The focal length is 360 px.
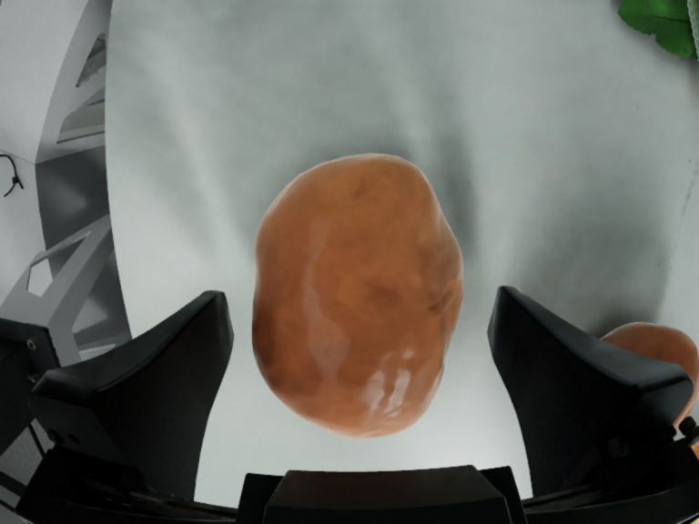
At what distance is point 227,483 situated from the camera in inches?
7.23

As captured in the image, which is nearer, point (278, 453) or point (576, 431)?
point (576, 431)

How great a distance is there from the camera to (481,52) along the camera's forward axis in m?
0.110

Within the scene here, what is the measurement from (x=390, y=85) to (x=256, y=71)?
4.8 centimetres

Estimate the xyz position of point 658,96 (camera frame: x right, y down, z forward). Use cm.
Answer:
(13.8, -7.4, 10.9)

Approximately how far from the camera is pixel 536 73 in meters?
0.111

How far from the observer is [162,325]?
0.295 feet

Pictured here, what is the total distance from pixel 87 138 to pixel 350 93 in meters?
0.277

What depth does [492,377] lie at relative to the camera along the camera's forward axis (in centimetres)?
15.3

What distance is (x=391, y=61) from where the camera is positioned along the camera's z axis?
0.370 ft

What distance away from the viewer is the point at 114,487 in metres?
0.052

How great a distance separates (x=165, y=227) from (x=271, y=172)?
5.0 cm

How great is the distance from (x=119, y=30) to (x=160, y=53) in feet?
0.085

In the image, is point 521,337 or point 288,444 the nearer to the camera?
point 521,337

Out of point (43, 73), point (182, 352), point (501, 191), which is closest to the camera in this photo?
point (182, 352)

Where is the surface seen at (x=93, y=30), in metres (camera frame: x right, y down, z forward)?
(-0.152, -0.137, 0.147)

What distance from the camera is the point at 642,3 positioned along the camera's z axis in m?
0.089
